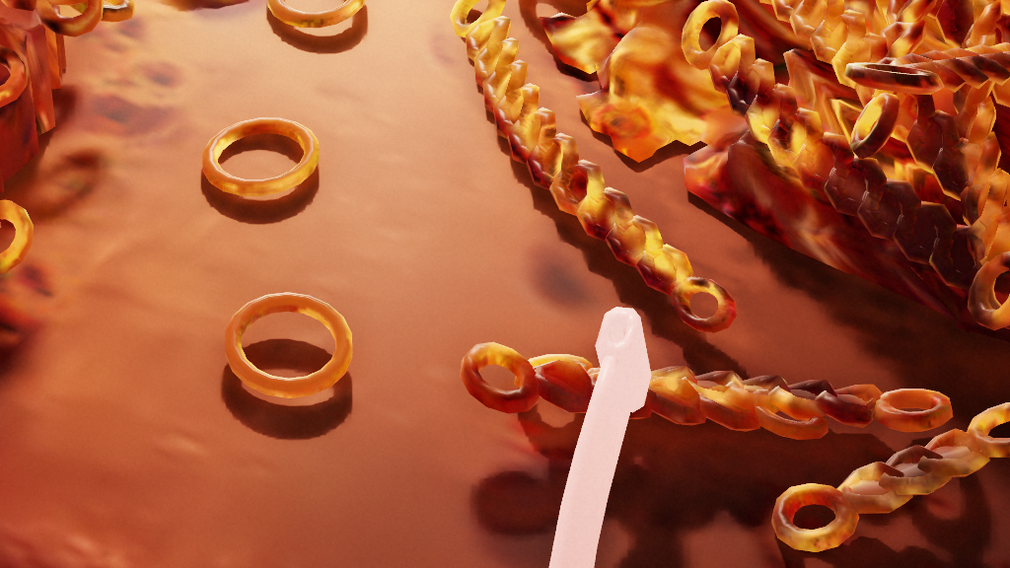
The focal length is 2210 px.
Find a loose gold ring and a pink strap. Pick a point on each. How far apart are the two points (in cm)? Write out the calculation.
Loose gold ring: at (276, 385), depth ≈ 48.6 cm
Pink strap: at (619, 332), depth ≈ 47.2 cm
Offset in the image plane ≈ 7.6 cm
Depth offset = 48.6 - 47.2 = 1.4 cm
Total distance = √(offset in the image plane² + depth offset²) = √(7.6² + 1.4²) = 7.7 cm
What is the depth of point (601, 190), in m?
0.53
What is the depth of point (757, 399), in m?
0.48
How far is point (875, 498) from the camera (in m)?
0.46
